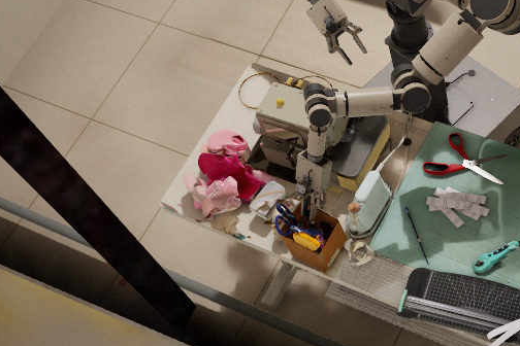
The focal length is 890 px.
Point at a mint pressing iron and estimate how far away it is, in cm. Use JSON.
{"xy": [362, 209], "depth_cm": 239.7}
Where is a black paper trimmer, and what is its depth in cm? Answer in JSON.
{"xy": [446, 308], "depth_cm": 230.7}
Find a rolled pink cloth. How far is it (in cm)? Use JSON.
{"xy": [230, 140], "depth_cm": 260.3}
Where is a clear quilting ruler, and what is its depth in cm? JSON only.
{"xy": [376, 286], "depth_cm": 239.0}
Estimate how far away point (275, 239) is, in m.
2.482
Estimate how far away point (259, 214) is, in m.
2.515
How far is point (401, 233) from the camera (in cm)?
245.3
